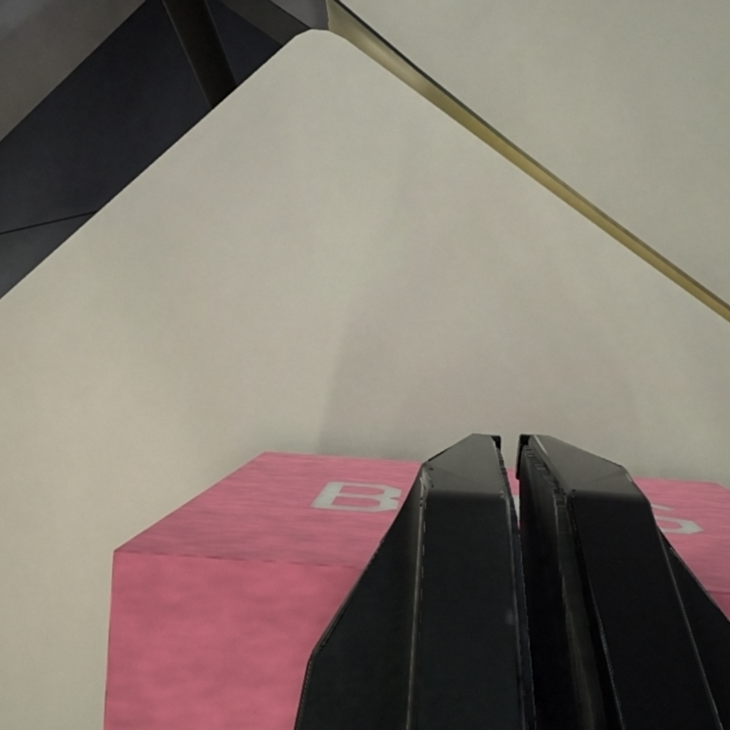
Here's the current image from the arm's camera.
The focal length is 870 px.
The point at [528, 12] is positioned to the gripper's right.
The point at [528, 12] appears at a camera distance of 10.8 inches.
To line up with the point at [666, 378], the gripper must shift right.
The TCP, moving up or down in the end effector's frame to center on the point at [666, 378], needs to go 2.3 inches down.
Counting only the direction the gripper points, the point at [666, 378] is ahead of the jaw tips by 4.7 inches.
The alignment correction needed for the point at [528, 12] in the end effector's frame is 0.5 inches to the right and 0.9 inches up.
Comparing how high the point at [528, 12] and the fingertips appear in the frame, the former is higher.
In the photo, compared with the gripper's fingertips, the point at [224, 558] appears lower.
